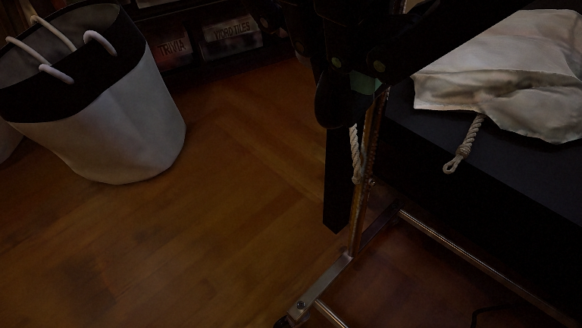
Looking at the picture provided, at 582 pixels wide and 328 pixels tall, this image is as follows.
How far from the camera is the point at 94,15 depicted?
993mm

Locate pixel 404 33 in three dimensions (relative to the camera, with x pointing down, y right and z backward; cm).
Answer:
(-3.7, 3.2, -9.6)

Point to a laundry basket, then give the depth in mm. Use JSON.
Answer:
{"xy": [47, 86], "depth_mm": 722}

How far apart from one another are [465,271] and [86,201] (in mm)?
1060

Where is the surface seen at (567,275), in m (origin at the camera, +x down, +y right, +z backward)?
(0.184, 0.459, -0.561)

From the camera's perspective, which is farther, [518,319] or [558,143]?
[518,319]

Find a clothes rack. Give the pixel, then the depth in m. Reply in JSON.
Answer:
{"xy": [356, 248], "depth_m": 0.686}

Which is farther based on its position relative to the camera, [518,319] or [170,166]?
[170,166]

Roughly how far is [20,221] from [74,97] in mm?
494

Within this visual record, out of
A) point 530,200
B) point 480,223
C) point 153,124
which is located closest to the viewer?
point 530,200

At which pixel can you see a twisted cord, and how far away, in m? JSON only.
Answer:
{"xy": [464, 151], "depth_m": 0.432}

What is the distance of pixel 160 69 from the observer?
1.306 metres

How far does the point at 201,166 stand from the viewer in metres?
1.074

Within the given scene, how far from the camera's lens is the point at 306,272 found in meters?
0.823

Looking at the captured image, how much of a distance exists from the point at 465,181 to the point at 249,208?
622mm

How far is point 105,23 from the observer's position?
39.80 inches

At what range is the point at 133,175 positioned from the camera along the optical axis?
40.02 inches

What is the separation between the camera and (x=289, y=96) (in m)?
1.279

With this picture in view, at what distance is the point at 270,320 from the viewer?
0.757 m

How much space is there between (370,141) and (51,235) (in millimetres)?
947
